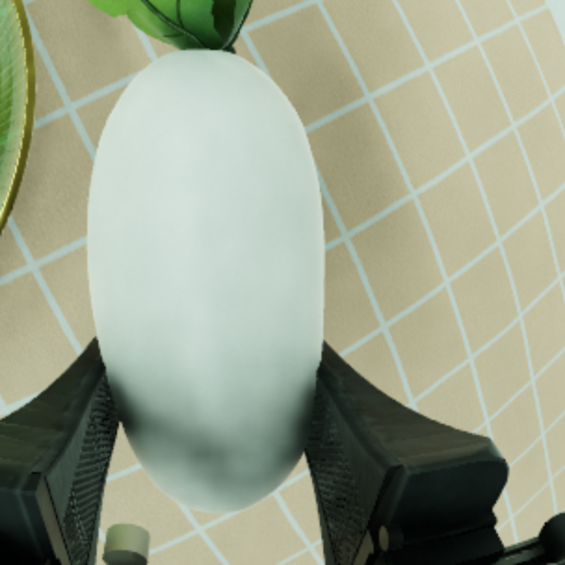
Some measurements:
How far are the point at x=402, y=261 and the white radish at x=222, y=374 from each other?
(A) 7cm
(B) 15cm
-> (B)
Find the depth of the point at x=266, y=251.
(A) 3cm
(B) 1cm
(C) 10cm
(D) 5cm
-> (C)
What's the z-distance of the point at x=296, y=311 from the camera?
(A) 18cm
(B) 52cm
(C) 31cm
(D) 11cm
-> (D)
